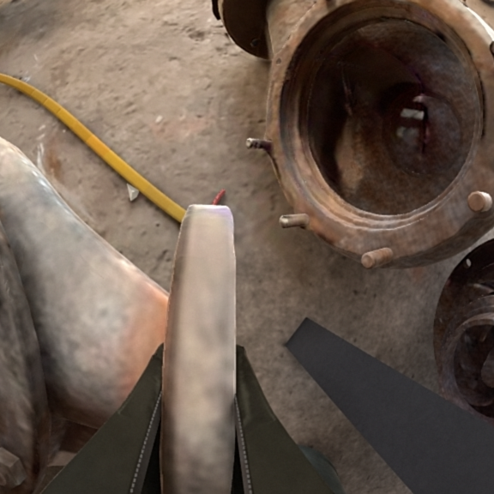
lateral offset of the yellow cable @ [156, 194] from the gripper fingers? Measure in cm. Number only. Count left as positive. 6.9
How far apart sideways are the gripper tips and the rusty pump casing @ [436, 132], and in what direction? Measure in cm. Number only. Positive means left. -25.1
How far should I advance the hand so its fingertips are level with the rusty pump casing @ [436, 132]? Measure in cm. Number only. 22.8
